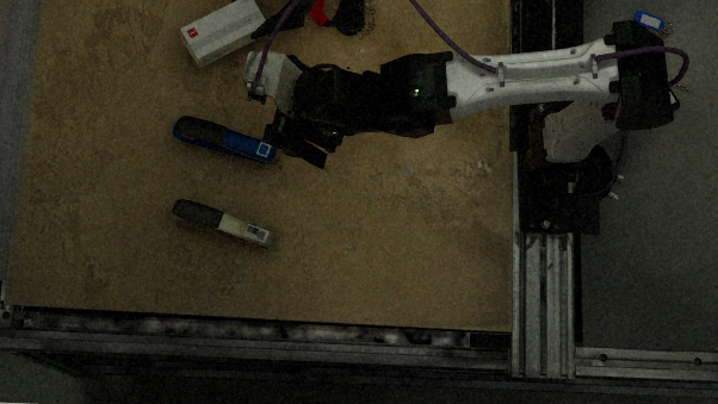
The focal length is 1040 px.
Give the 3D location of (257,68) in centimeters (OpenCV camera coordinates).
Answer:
(-11.8, -15.4, 120.3)

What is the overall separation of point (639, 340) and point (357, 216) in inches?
17.44

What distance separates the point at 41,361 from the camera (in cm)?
165.1

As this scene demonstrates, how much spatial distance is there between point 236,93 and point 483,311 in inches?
18.71

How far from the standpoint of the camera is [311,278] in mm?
1471

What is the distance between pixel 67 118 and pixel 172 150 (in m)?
0.156

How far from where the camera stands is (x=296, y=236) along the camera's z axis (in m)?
1.482

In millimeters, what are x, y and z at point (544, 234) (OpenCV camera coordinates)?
(269, 47, 1521)

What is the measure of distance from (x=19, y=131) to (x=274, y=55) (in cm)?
46.6

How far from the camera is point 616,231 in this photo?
1.540m

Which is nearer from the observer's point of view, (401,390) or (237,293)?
(237,293)

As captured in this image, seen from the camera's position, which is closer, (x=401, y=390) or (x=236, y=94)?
(x=236, y=94)

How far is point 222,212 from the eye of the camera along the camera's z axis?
1.423 meters

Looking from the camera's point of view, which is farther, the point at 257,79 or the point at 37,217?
the point at 37,217

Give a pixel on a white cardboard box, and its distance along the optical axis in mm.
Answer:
(203, 36), 1465 mm

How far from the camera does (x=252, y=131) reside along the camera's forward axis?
1.507 m

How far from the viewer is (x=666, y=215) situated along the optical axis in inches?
61.25

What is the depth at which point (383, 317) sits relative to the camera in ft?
4.829
